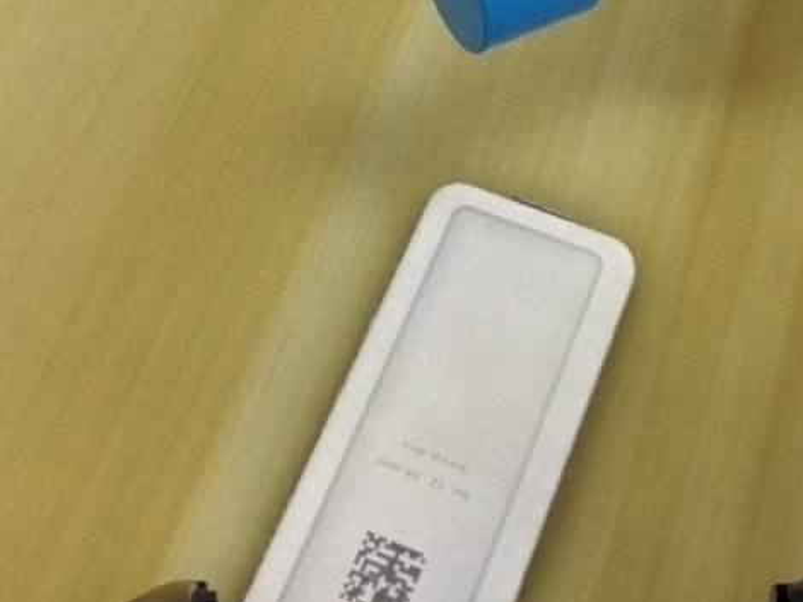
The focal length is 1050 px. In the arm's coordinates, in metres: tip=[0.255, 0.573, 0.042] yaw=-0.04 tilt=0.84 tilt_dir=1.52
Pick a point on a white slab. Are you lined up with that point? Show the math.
White slab: pixel (518, 377)
Going straight down, the gripper lands: below the picture
Error right in the picture ~ 0.010 m
Error up in the picture ~ 0.054 m
Picture right, in the arm's axes = (cos(yaw), sin(yaw)) = (cos(-0.04), sin(-0.04)) = (0.999, -0.040)
Picture up, in the arm's axes = (-sin(yaw), cos(yaw)) = (0.040, 0.999)
Move = error right * picture right + error up * picture up = 0.010 * (0.999, -0.040) + 0.054 * (0.040, 0.999) = (0.012, 0.054) m
Target = tip + move = (0.255, 0.573) + (0.012, 0.054) = (0.267, 0.627) m
Length of the move = sqrt(0.012**2 + 0.054**2) = 0.055 m
Lined up (within 0.02 m)? 0.055 >= 0.02, so no
